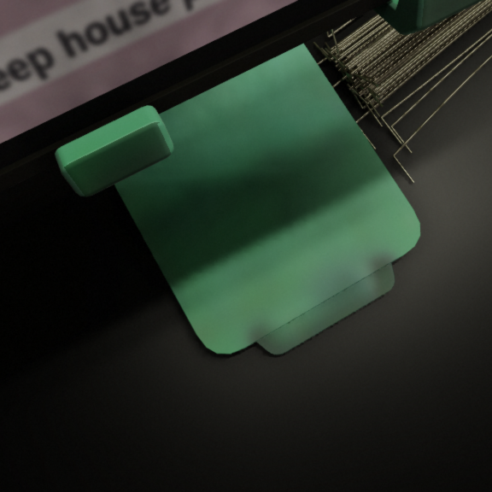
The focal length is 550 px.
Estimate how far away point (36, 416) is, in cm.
13.7
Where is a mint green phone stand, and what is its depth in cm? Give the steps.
Position in the image: (251, 251)
Opposite edges: (157, 263), (360, 129)
Size in the image = √((360 − 157)² + (263 − 129)²) = 243 px
Real size ≈ 6.5 cm
Depth = focal length × real size / size in the image = 550 × 6.5 / 243 = 14.7 cm
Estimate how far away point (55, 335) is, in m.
0.14
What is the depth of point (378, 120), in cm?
15.2
